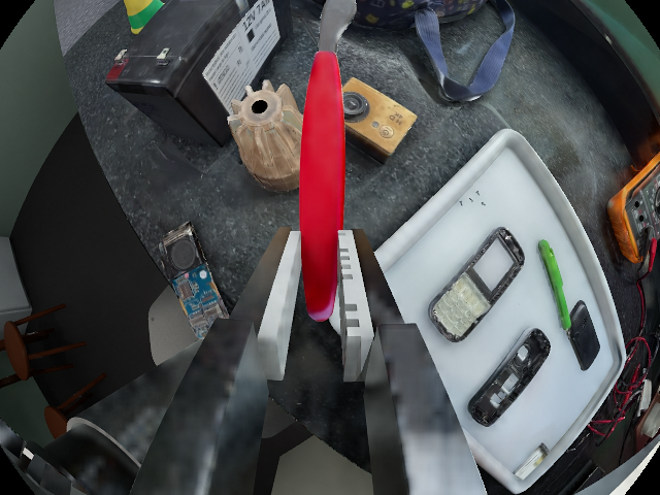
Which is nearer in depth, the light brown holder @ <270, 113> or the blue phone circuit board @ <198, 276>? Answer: The light brown holder is nearer the lens.
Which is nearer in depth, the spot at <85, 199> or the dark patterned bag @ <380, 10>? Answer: The dark patterned bag @ <380, 10> is nearer the lens.
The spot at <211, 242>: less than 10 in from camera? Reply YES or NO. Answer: YES.
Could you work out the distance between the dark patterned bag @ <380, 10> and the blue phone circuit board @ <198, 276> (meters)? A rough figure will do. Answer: My estimate is 0.29 m.
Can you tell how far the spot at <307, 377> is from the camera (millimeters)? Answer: Somewhere near 193 mm.
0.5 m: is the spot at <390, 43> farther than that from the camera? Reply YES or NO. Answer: NO.
